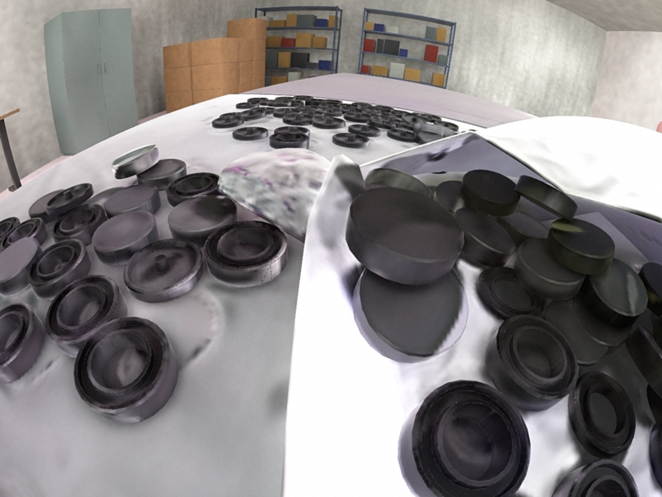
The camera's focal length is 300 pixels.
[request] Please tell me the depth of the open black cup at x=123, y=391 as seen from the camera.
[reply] 5.8 centimetres.
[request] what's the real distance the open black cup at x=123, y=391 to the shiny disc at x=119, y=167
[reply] 14.1 centimetres.
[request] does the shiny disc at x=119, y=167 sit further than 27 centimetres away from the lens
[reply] No.
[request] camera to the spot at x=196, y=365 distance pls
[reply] 7.7 centimetres.
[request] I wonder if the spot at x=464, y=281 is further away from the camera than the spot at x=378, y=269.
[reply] Yes.
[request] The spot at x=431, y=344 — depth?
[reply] 7.2 centimetres.
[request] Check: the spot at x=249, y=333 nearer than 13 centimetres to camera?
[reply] Yes.
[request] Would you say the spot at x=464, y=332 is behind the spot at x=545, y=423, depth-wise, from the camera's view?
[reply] Yes.
